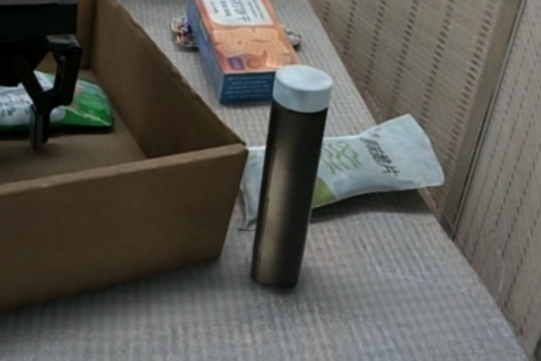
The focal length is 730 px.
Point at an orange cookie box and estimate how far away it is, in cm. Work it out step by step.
Location: (226, 38)
Edges: (201, 55), (281, 25)
Size in the image = sqrt((281 - 201)**2 + (55 - 25)**2) = 85 px
True size ~ 10.6 cm
Depth = focal length * true size / size in the image = 730 * 10.6 / 85 = 91.0 cm
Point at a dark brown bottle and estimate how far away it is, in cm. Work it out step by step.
Location: (282, 156)
Edges: (260, 190), (312, 199)
Size in the image = sqrt((312 - 260)**2 + (199 - 190)**2) = 53 px
True size ~ 3.9 cm
Depth = focal length * true size / size in the image = 730 * 3.9 / 53 = 53.7 cm
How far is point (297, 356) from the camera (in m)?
0.507
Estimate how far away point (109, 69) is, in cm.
77.3
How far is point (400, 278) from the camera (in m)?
0.598
